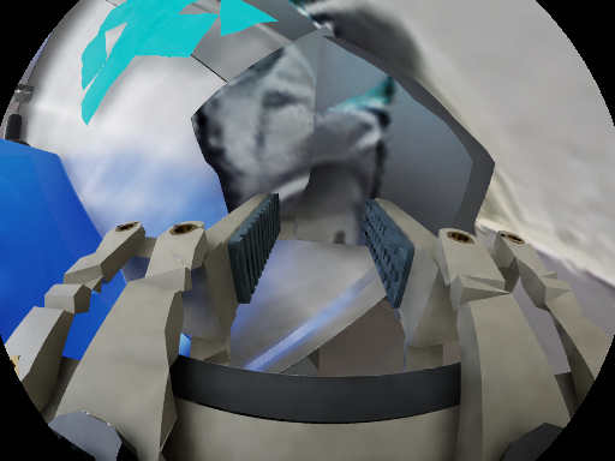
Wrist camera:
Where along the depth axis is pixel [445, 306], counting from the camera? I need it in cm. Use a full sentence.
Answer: As far as I can tell, pixel [445, 306] is 3.8 cm from the camera.
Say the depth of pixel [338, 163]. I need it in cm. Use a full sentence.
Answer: The depth of pixel [338, 163] is 9.0 cm.
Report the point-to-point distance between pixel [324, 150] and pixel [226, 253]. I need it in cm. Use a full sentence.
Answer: In the real scene, pixel [324, 150] and pixel [226, 253] are separated by 6.2 cm, point to point.
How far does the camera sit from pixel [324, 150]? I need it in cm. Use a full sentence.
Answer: The estimated depth of pixel [324, 150] from the camera is 9.0 cm.
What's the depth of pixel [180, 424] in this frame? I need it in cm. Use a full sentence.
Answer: The range from the camera to pixel [180, 424] is 1.2 cm.
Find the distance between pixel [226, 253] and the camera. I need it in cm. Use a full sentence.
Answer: The photo places pixel [226, 253] at a depth of 4.9 cm.
